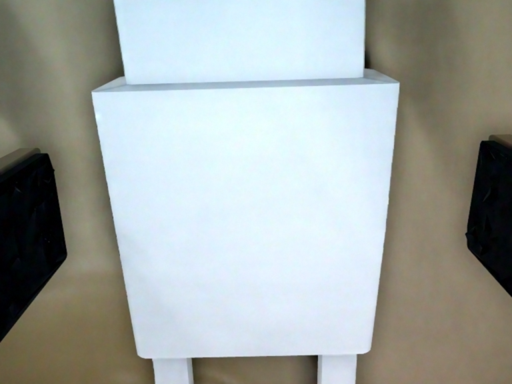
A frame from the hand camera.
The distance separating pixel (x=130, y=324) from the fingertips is 0.057 metres.
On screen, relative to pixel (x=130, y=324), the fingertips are higher.
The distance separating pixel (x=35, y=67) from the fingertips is 0.057 metres.
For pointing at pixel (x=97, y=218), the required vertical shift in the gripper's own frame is down.
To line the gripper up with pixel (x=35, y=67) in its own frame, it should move 0.049 metres left and 0.024 metres up.
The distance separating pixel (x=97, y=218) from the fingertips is 0.045 metres.
